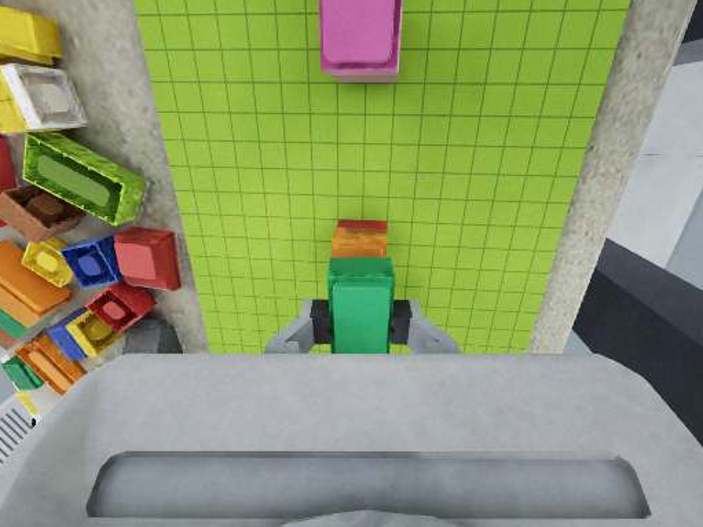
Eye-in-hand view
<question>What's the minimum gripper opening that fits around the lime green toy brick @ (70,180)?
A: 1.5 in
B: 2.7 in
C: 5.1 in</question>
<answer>A</answer>
